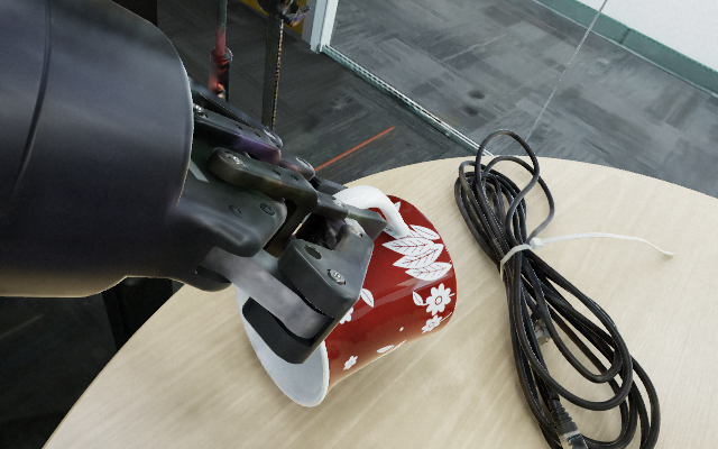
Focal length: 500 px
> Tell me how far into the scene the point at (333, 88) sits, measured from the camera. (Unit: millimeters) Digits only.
1937
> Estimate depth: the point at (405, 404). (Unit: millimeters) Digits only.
315
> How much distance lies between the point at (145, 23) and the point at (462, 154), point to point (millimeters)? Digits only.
1778
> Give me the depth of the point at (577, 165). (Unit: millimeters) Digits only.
555
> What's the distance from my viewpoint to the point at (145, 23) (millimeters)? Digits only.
118
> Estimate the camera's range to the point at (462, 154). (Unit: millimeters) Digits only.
1831
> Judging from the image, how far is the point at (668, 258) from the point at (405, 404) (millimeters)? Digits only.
320
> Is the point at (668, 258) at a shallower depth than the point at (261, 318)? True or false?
false
